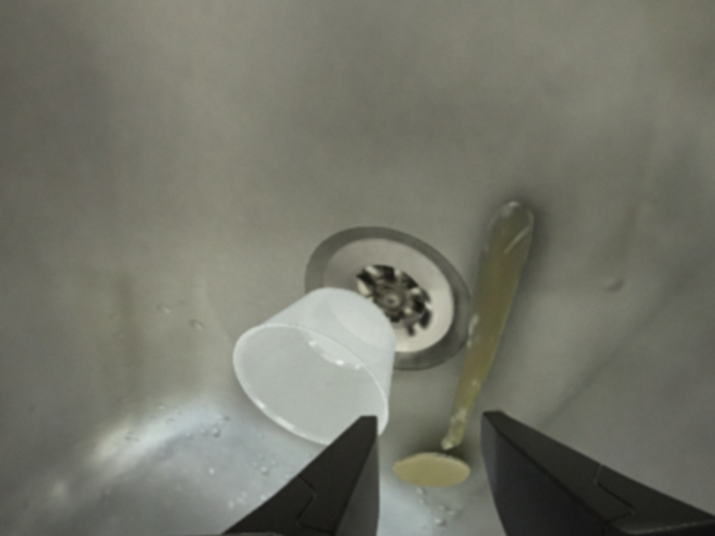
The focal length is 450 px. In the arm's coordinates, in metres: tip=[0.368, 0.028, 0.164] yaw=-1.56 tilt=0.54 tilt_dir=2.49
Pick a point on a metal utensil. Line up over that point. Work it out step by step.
Metal utensil: at (491, 312)
Where the gripper would land: (480, 270)
Gap right in the image: about 0.006 m
Gap up in the image: about -0.014 m
Image right, in the arm's axes = (cos(yaw), sin(yaw)) = (cos(-1.56), sin(-1.56)) = (0.011, -1.000)
Image up, in the arm's axes = (-sin(yaw), cos(yaw)) = (1.000, 0.011)
Move = gap right * image right + gap up * image up = 0.006 * (0.011, -1.000) + (-0.014) * (1.000, 0.011) = (-0.014, -0.006) m
Target = tip + move = (0.368, 0.028) + (-0.014, -0.006) = (0.354, 0.022) m
Distance to move = sqrt((-0.014)^2 + (-0.006)^2) = 0.015 m
Lined up before the move (within 0.02 m)? 0.015 < 0.02, so yes
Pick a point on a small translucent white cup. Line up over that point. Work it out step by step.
Small translucent white cup: at (328, 328)
Where the gripper would land: (480, 270)
Gap right in the image: about -0.049 m
Gap up in the image: about -0.016 m
Image right, in the arm's axes = (cos(yaw), sin(yaw)) = (cos(-1.56), sin(-1.56)) = (0.011, -1.000)
Image up, in the arm's axes = (-sin(yaw), cos(yaw)) = (1.000, 0.011)
Move = gap right * image right + gap up * image up = -0.049 * (0.011, -1.000) + (-0.016) * (1.000, 0.011) = (-0.017, 0.049) m
Target = tip + move = (0.368, 0.028) + (-0.017, 0.049) = (0.351, 0.077) m
Distance to move = sqrt((-0.017)^2 + 0.049^2) = 0.052 m
Lined up before the move (within 0.02 m)? 0.052 >= 0.02, so no
